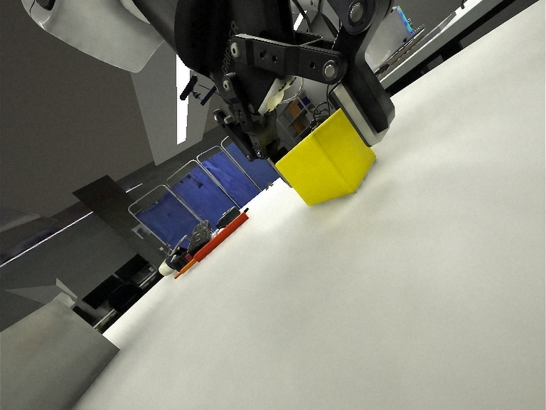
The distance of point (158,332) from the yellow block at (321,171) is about 21.9 cm.
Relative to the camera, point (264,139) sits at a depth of 15.1 cm.
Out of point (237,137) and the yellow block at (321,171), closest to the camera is the yellow block at (321,171).
